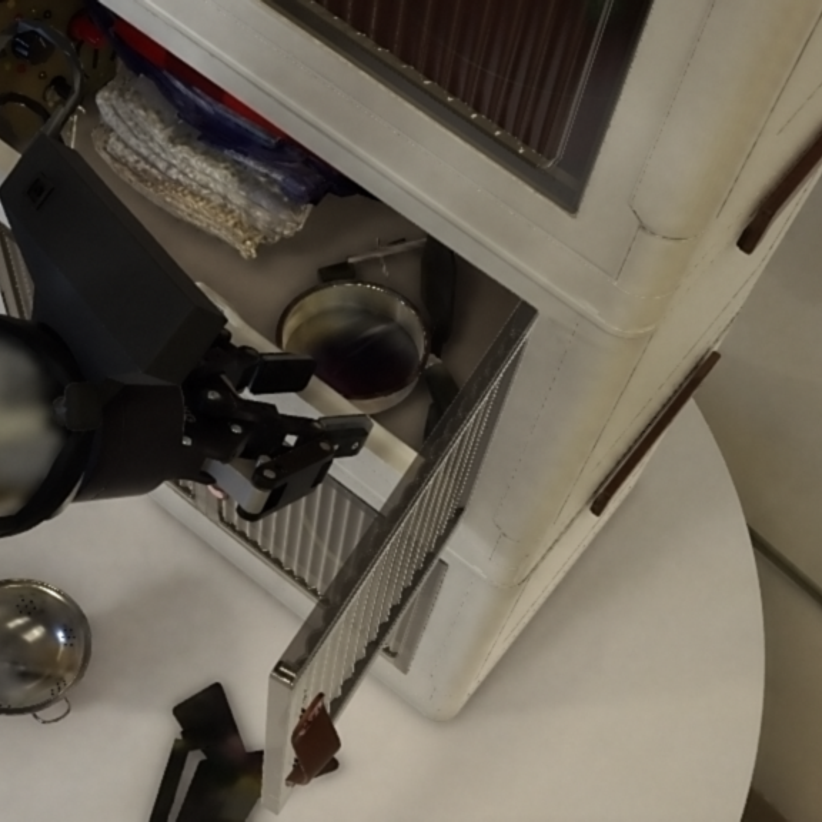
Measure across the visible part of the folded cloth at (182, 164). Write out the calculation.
Physical span ≈ 13.9 cm
Opposite edges: (95, 97), (278, 239)
Span in pixels = √((278 − 95)² + (239 − 97)²) = 232 px
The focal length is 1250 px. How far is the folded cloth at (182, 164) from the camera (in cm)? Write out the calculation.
Distance from the camera = focal length × physical span / span in pixels = 1250 × 13.9 / 232 = 74.9 cm
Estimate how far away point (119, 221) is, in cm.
50.6
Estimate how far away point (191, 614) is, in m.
0.963
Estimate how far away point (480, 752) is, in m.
0.943
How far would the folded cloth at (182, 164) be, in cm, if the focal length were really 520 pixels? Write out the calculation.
Distance from the camera = focal length × physical span / span in pixels = 520 × 13.9 / 232 = 31.2 cm
